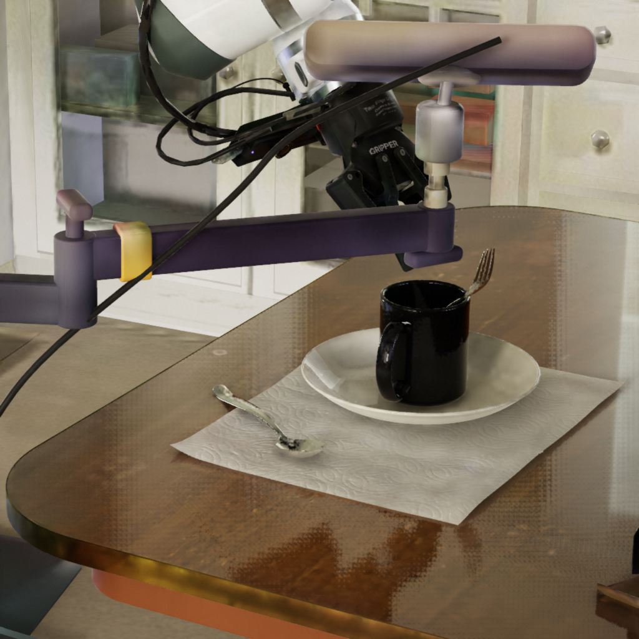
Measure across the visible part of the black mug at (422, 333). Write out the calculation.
True span: about 12.3 cm
Edge pixels: (420, 406), (425, 279)
Apparent span = sqrt((425 - 420)^2 + (406 - 279)^2) = 127 px
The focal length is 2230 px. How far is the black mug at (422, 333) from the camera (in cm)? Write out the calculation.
Depth = focal length * true span / apparent span = 2230 * 12.3 / 127 = 216.0 cm
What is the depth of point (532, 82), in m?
1.344
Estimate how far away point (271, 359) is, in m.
2.164
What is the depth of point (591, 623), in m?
1.668
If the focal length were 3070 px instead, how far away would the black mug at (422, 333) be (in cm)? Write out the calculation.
Depth = focal length * true span / apparent span = 3070 * 12.3 / 127 = 297.3 cm
